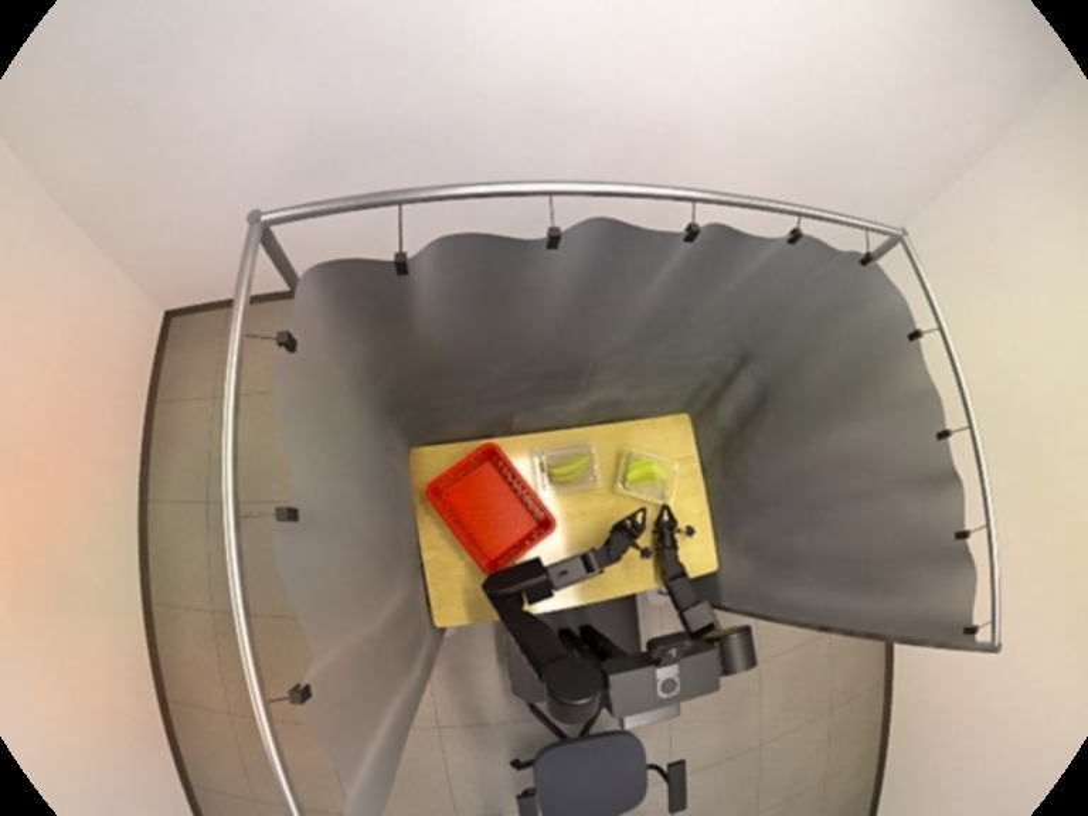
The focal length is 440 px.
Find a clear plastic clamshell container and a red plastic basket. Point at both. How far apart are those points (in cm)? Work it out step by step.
Clear plastic clamshell container: at (656, 480), depth ≈ 138.0 cm
Red plastic basket: at (502, 476), depth ≈ 141.1 cm
Offset in the image plane ≈ 50.3 cm
Depth offset = 141.1 - 138.0 = 3.1 cm
Straight-line distance = sqrt(offset in the image plane^2 + depth offset^2) = sqrt(50.3^2 + 3.1^2) = 50.4 cm
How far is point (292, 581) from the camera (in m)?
0.380
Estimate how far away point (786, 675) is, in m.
2.021
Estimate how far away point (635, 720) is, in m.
0.862
